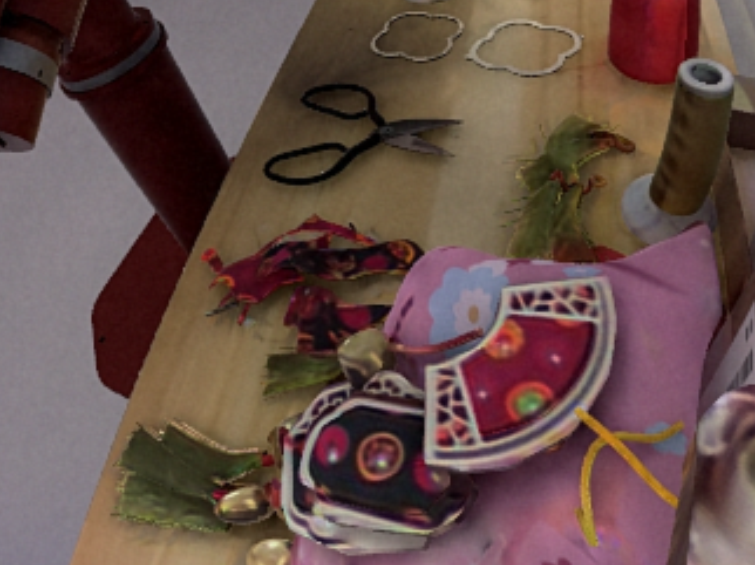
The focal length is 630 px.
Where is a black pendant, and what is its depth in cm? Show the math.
Pixel: (402, 491)
Opposite edges: (381, 532), (400, 396)
Apparent size = sqrt((400 - 381)^2 + (532 - 396)^2) = 137 px
Physical size ≈ 6.0 cm
Distance from the camera = focal length * physical size / apparent size = 630 * 6.0 / 137 = 27.6 cm
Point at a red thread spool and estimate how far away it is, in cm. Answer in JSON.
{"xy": [641, 26], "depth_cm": 36.8}
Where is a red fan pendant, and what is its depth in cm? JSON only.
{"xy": [484, 385], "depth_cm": 25.0}
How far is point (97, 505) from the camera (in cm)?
36.8
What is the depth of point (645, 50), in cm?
38.1
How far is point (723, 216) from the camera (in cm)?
32.9
